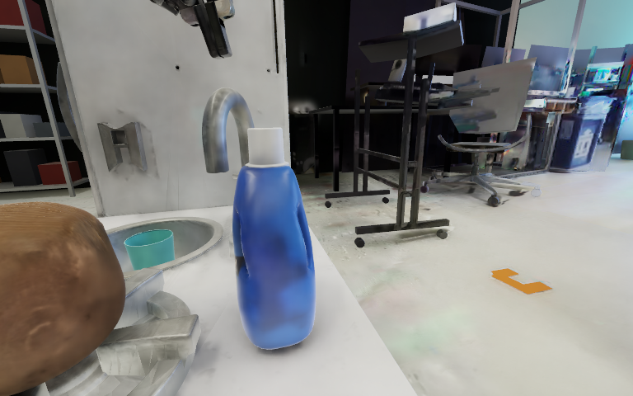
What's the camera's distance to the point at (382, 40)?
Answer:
1182 millimeters
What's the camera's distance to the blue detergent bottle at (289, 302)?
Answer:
143 millimeters
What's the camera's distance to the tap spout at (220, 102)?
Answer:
230 millimeters
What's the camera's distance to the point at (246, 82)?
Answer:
407 millimeters
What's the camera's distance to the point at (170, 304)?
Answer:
183 millimeters
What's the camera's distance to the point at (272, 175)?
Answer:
143 millimeters
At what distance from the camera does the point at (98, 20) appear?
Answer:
345 millimeters
